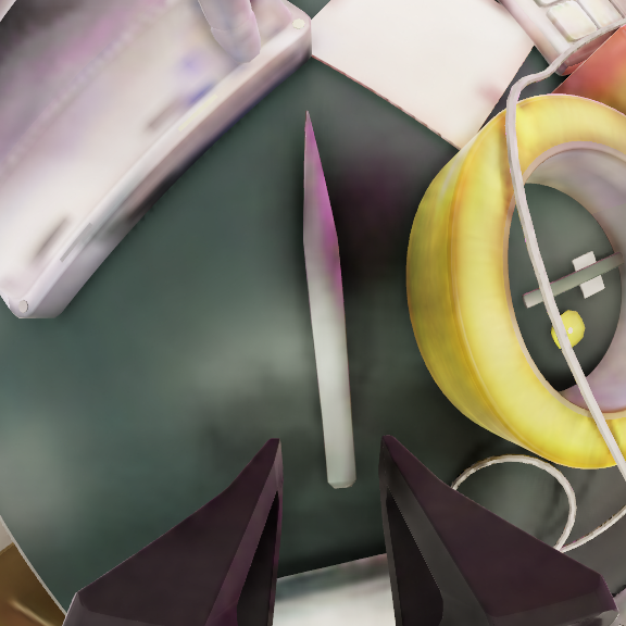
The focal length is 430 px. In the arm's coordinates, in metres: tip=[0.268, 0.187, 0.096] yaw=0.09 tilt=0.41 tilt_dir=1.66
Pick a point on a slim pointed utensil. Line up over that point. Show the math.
Slim pointed utensil: at (345, 454)
Where the gripper would land: (329, 433)
Error right in the image: about 0.005 m
Error up in the image: about -0.008 m
Image right, in the arm's axes = (cos(yaw), sin(yaw)) = (cos(0.09), sin(0.09)) = (0.996, 0.090)
Image up, in the arm's axes = (-sin(yaw), cos(yaw)) = (-0.090, 0.996)
Move = error right * image right + error up * image up = 0.005 * (0.996, 0.090) + (-0.008) * (-0.090, 0.996) = (0.006, -0.008) m
New position = tip + move = (0.268, 0.187) + (0.006, -0.008) = (0.274, 0.179) m
Length of the move = sqrt(0.006^2 + (-0.008)^2) = 0.010 m
Lined up before moving (within 0.02 m)? 0.010 < 0.02, so yes
